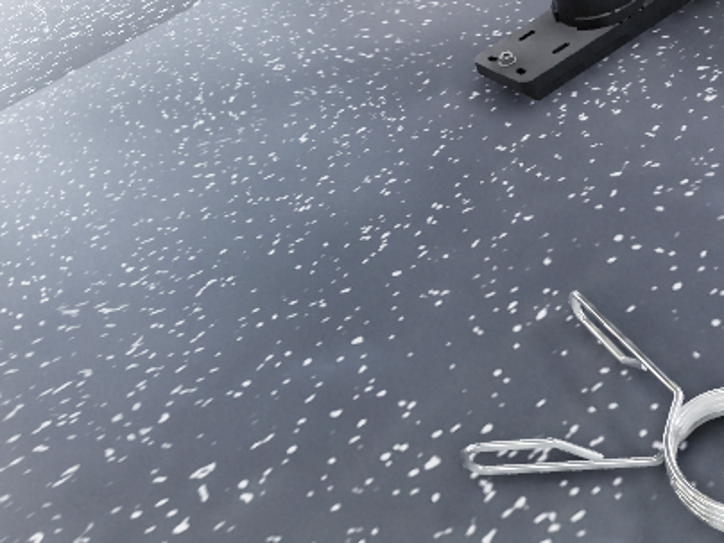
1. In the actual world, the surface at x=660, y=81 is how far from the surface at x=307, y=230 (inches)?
10.2
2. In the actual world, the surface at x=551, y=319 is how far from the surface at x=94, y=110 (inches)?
23.8
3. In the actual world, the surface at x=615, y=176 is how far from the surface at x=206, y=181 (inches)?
12.9
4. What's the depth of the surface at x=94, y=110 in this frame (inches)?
32.6
